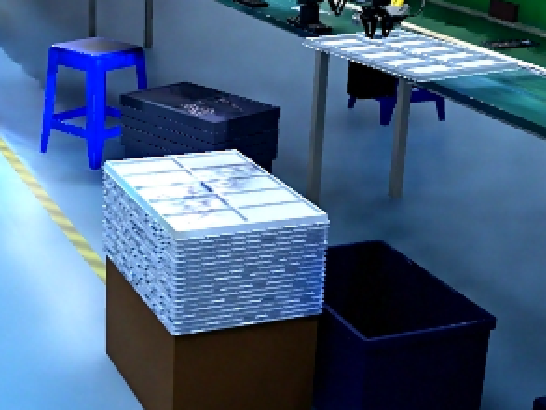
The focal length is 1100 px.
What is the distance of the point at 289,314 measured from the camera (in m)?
2.70

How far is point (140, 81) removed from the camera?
480.6 cm

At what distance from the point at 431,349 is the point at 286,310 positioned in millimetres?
366

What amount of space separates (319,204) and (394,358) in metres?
1.78

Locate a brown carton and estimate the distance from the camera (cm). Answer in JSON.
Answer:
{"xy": [198, 407], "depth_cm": 267.8}

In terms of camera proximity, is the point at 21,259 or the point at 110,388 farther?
the point at 21,259

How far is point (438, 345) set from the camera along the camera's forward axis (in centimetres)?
273.7

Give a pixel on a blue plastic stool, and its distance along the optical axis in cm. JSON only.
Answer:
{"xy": [105, 53], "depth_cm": 462.3}

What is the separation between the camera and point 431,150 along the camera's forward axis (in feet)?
17.14

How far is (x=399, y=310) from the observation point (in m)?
3.17

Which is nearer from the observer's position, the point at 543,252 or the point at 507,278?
the point at 507,278

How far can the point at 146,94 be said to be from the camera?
4.28 meters

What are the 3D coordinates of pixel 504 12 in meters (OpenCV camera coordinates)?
(0.781, -0.655, 3.805)

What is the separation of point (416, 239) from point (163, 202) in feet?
5.39

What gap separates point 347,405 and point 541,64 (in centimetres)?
116.0

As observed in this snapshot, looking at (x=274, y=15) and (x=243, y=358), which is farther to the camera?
(x=274, y=15)

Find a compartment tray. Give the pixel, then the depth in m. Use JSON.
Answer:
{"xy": [410, 58], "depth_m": 3.150}

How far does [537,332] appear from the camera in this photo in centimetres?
344.4

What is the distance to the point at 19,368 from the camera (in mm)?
3026

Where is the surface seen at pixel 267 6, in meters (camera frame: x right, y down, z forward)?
(-0.020, -0.702, 3.898)
